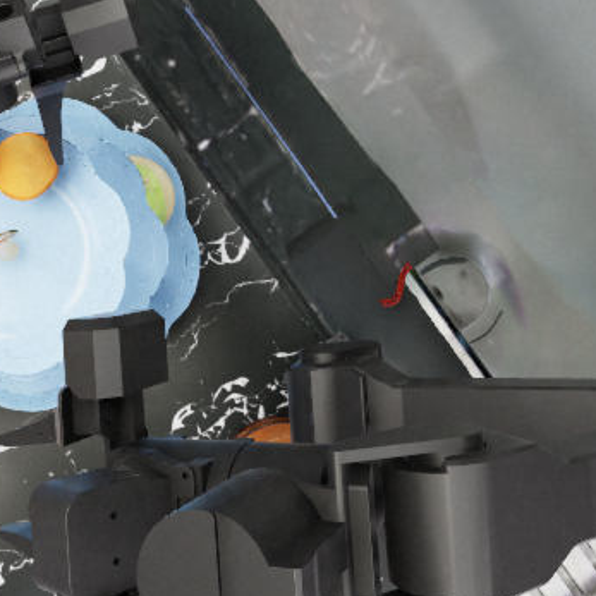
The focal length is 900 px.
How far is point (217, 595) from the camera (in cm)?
32.8
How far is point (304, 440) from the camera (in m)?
0.645
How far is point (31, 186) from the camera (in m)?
0.547
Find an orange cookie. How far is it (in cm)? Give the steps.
Position in the image: (16, 179)
Edge pixels: (10, 136), (35, 197)
Size in pixels = √((35 - 10)² + (197 - 136)²) = 66 px
Physical size ≈ 4.1 cm
Depth = focal length × physical size / size in pixels = 900 × 4.1 / 66 = 55.9 cm
